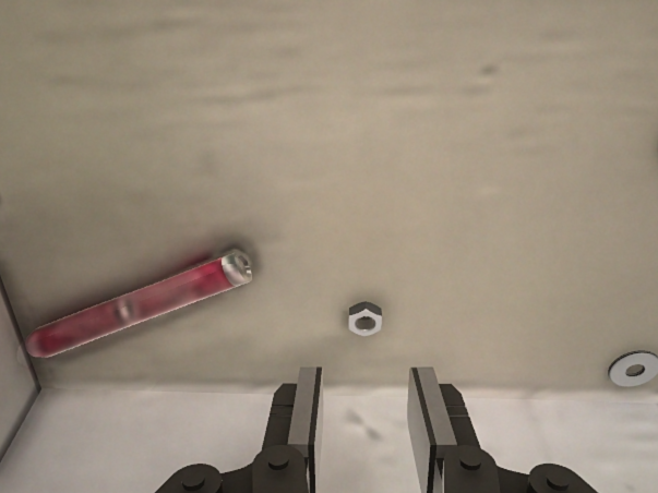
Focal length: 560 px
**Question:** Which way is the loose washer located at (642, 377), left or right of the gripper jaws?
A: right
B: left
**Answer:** A: right

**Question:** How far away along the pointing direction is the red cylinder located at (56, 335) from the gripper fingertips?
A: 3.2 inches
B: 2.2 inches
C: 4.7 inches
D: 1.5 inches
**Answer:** D: 1.5 inches

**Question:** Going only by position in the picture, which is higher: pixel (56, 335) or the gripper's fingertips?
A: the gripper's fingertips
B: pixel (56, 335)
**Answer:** B: pixel (56, 335)

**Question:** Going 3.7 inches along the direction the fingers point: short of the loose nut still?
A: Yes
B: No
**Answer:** B: No

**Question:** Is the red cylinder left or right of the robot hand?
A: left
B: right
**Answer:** A: left

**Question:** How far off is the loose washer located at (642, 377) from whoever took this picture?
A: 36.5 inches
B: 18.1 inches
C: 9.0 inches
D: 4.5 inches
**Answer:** C: 9.0 inches

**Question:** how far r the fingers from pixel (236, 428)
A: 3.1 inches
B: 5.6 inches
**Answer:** A: 3.1 inches

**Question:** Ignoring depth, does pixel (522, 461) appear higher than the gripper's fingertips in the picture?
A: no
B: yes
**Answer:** A: no

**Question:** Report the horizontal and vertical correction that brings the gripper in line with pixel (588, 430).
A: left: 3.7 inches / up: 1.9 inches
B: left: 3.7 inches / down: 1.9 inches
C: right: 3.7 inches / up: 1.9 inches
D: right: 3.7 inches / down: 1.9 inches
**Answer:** D: right: 3.7 inches / down: 1.9 inches

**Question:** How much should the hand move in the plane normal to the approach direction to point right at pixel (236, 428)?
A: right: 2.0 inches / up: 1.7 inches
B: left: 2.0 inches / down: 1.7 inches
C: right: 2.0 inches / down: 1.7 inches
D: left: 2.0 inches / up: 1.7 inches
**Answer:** B: left: 2.0 inches / down: 1.7 inches

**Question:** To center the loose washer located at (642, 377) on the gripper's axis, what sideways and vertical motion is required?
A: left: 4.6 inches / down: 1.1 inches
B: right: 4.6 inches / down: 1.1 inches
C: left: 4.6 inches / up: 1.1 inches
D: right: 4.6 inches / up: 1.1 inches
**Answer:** B: right: 4.6 inches / down: 1.1 inches

